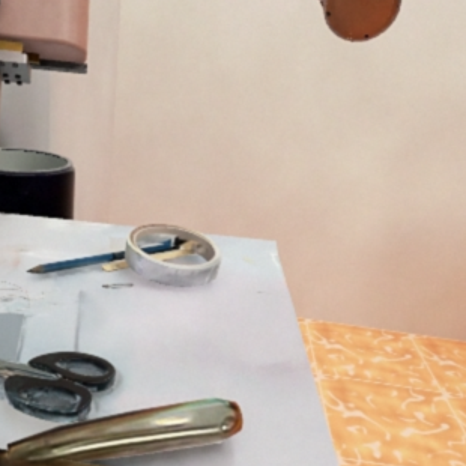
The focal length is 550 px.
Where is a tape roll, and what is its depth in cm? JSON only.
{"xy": [176, 277], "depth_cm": 45.6}
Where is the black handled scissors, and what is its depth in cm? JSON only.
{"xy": [47, 381], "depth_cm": 30.3}
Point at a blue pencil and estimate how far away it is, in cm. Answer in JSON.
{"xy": [93, 260], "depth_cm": 47.5}
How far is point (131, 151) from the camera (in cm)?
197.8
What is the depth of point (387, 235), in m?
2.00
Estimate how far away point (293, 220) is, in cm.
201.7
